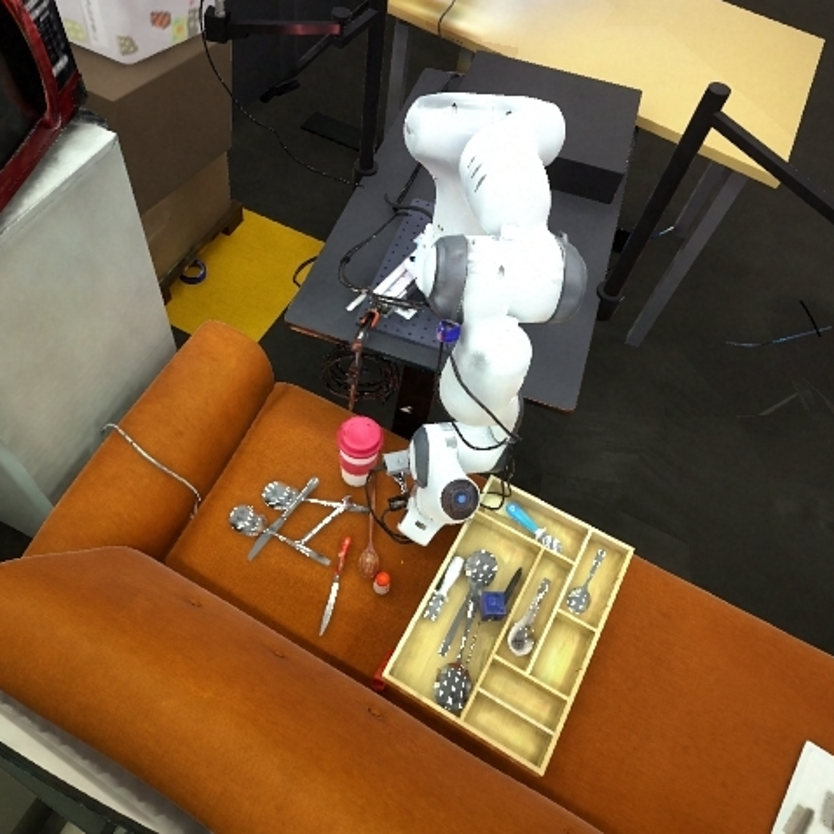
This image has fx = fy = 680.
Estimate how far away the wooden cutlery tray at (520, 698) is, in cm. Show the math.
True size ≈ 45.3 cm
Edges: (457, 727), (572, 516)
Size in pixels = √((572 − 457)² + (727 − 516)²) = 240 px
Distance = focal length × true size ÷ size in pixels = 680 × 45.3 ÷ 240 = 128.3 cm
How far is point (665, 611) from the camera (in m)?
1.395
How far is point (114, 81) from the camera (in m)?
1.632
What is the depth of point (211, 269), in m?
2.434
